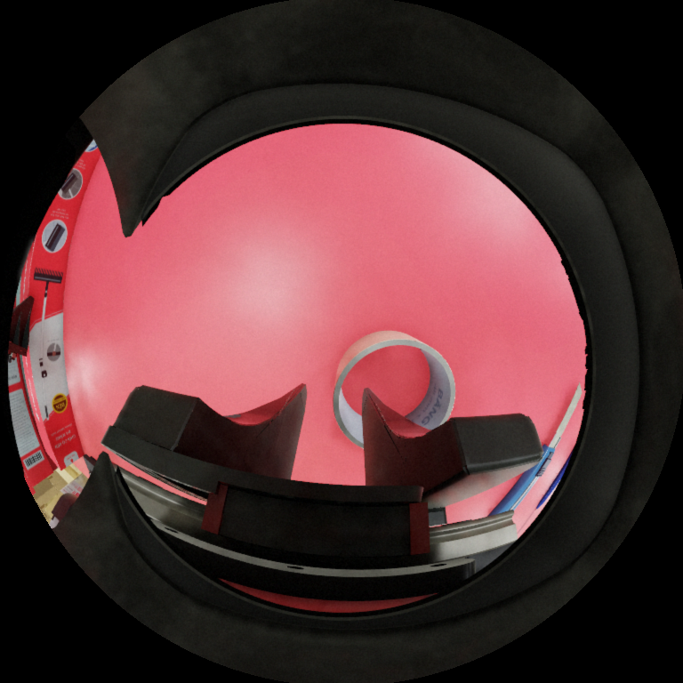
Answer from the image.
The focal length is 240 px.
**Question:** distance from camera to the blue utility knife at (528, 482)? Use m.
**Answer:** Close to 0.197 m.

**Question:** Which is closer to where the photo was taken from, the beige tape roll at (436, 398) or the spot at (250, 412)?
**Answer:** I'd say the spot at (250, 412).

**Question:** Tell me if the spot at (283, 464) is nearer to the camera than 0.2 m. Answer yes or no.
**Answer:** Yes

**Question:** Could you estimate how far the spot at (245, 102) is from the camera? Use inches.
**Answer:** 0.4 in, roughly.

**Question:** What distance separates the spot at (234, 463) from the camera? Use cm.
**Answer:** That's 5.1 cm.

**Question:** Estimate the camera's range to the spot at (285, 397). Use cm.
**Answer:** Around 11.0 cm.

